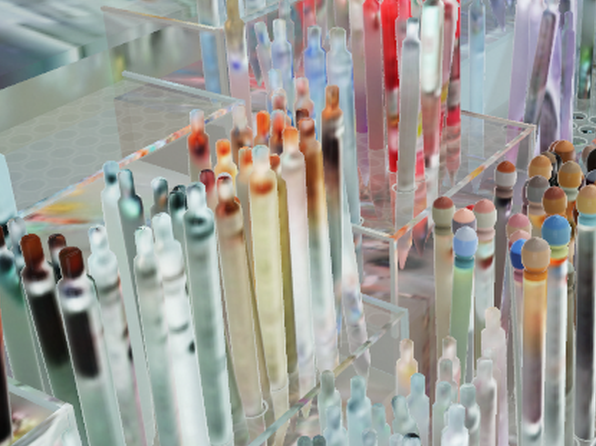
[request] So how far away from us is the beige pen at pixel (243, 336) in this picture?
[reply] ~411 millimetres
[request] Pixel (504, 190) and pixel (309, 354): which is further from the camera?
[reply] pixel (504, 190)
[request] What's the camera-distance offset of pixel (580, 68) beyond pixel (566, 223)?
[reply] ~234 millimetres
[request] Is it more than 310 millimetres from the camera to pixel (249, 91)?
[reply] yes
